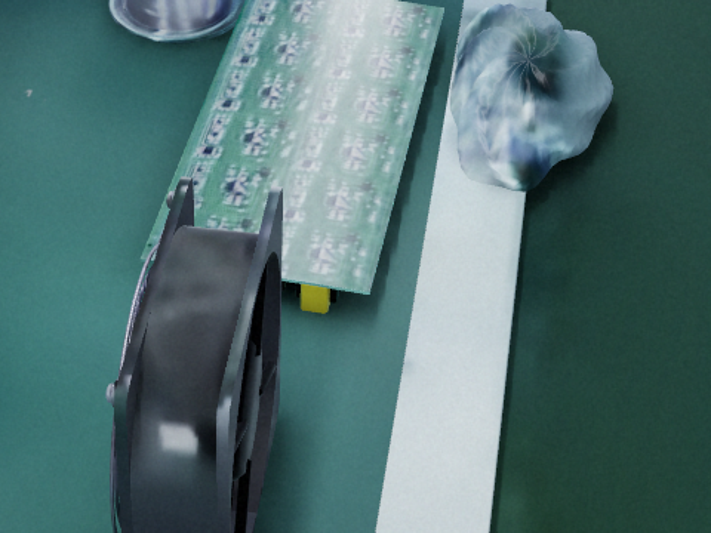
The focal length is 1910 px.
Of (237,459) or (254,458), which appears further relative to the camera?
(254,458)

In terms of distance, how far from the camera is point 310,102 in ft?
2.96

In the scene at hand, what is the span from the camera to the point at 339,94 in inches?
35.79

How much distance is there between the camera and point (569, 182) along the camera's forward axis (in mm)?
914

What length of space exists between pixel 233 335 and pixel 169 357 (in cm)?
2.2

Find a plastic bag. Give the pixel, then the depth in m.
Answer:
(545,104), 0.907 m

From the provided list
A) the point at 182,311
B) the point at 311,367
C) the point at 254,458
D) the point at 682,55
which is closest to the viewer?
the point at 182,311

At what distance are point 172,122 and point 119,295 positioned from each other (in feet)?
0.41

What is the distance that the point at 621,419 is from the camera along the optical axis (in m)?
0.80

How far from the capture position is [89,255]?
0.84 meters

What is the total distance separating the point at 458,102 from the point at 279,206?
25.2 centimetres

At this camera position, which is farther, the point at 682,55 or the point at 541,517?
the point at 682,55

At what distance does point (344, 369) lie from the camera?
79.6 cm

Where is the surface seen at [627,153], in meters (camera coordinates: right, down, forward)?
(0.133, -0.055, 0.933)

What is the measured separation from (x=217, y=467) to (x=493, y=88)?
34.7 cm

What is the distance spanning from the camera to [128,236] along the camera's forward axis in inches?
33.63

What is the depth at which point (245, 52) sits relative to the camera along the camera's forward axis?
0.93m

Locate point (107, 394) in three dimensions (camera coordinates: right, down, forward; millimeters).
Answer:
(-80, 42, 621)

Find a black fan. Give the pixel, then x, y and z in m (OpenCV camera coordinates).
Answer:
(206, 351), at (-0.049, 0.028, 0.636)
